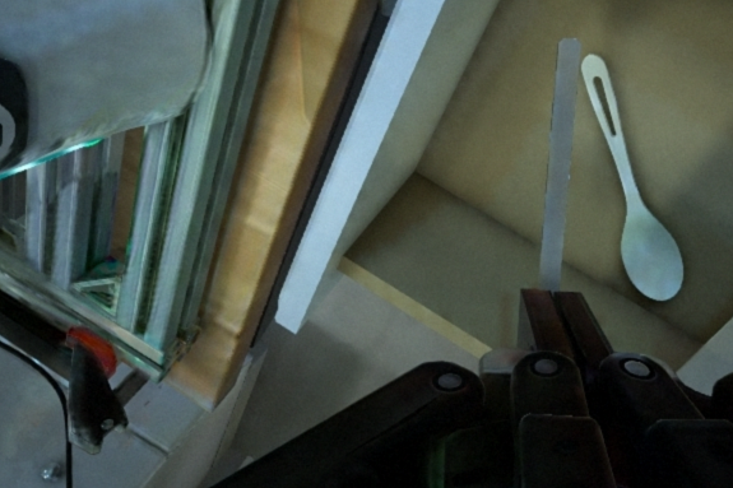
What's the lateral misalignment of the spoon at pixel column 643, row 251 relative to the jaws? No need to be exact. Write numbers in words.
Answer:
Ten centimetres to the right
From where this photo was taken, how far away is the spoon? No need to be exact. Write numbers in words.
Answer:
Thirty-nine centimetres
